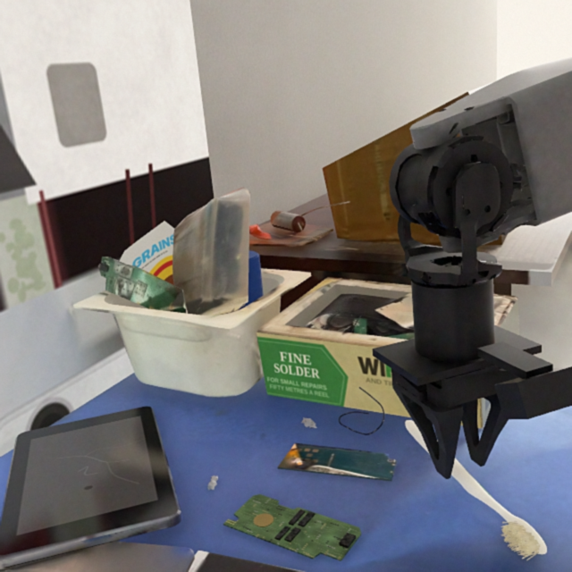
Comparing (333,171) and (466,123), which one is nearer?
(466,123)

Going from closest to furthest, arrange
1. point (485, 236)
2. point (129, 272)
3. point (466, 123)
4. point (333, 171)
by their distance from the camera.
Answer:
point (466, 123), point (485, 236), point (129, 272), point (333, 171)

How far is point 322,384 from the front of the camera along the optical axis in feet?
2.123

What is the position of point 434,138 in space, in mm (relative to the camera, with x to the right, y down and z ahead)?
(97, -96, 428)

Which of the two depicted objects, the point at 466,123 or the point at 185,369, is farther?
the point at 185,369

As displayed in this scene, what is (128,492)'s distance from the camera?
51.1cm

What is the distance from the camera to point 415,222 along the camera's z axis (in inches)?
18.53

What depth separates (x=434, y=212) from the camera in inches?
16.60

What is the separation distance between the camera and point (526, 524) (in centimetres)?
44.2

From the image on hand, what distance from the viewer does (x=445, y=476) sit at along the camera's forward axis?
0.497 metres

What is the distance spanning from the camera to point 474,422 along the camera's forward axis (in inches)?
20.42

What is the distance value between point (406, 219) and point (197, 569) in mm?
287

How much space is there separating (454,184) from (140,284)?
399mm

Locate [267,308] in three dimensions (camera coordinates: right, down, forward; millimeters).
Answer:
(-19, 24, 697)

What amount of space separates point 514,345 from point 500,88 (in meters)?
0.181

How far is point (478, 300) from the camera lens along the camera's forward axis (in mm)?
448

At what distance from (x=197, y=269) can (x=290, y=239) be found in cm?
25.6
